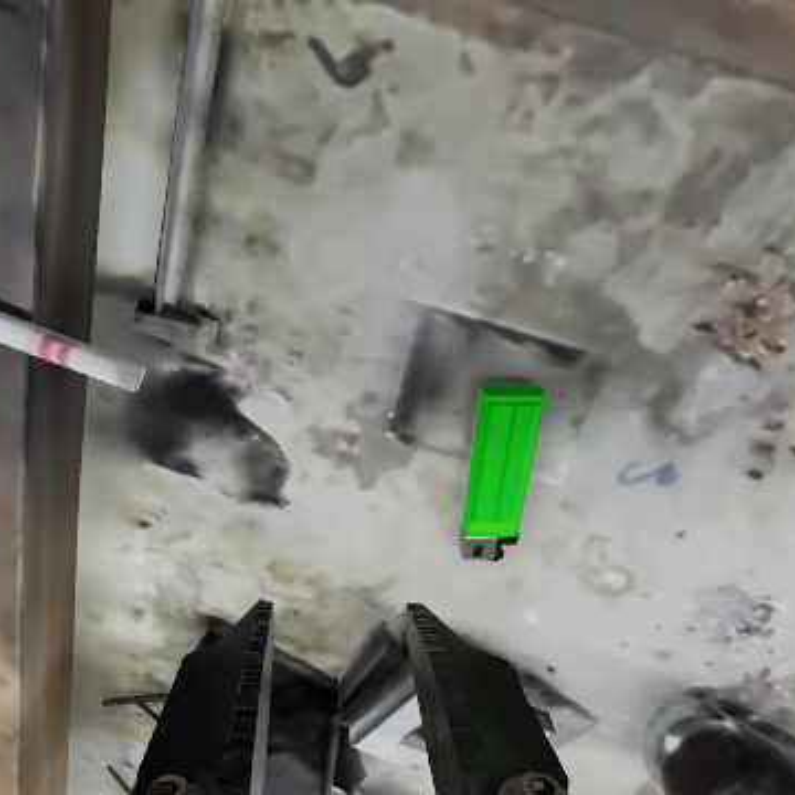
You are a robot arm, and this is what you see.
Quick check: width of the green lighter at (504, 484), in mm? Looks like 23 millimeters.
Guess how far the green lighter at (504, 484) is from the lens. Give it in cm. Depth: 21.1 centimeters.
